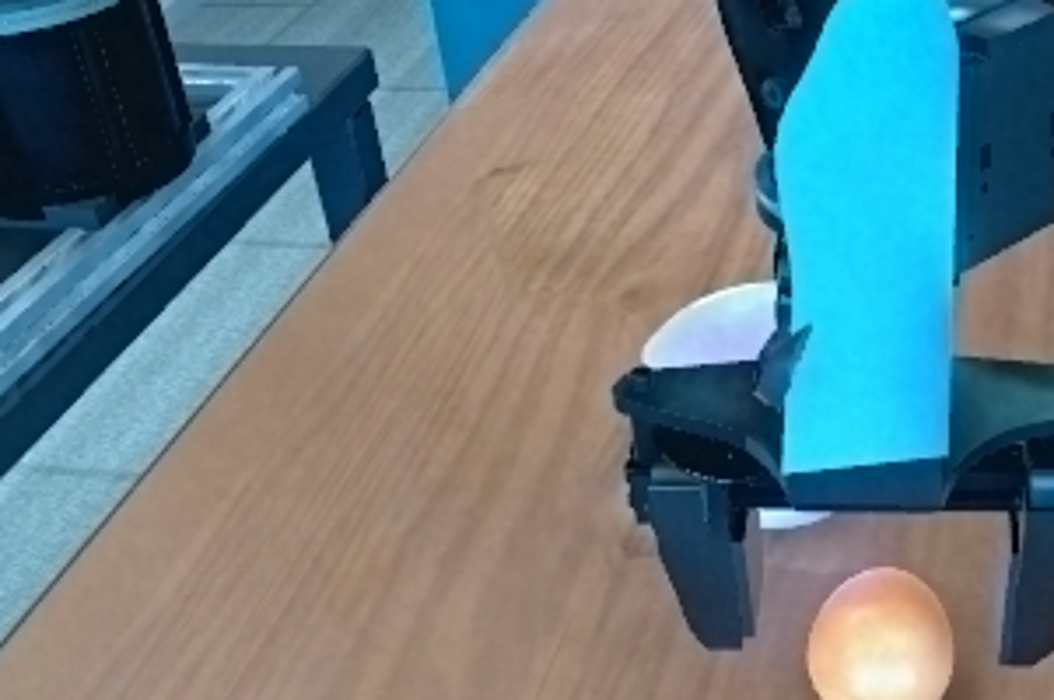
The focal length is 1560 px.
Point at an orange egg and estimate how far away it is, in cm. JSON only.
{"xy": [866, 628], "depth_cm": 32.3}
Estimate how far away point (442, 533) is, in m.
0.407
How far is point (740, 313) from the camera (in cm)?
41.1
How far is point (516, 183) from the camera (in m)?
0.568
